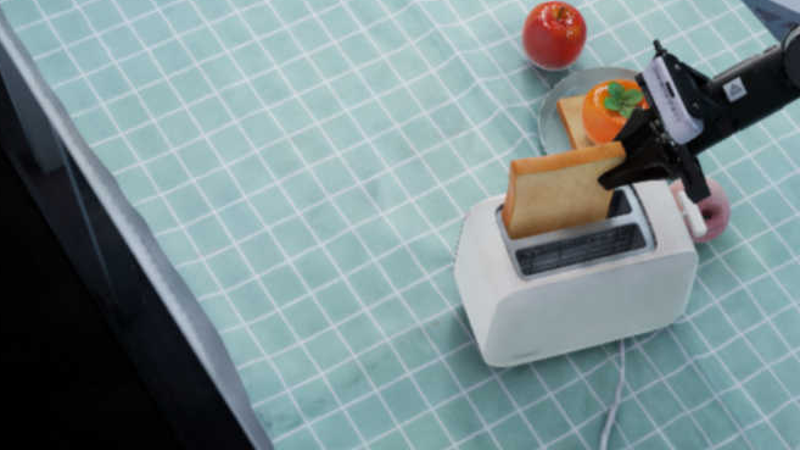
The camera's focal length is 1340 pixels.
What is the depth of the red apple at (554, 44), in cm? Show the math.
Real size ≈ 7.9 cm
Edges: (554, 1), (554, 70)
Size in the image = 70 − 1 = 69 px
Distance = focal length × real size ÷ size in the image = 1340 × 7.9 ÷ 69 = 153.4 cm
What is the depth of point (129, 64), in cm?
153.6
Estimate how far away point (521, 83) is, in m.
1.594
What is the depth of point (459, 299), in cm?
144.7
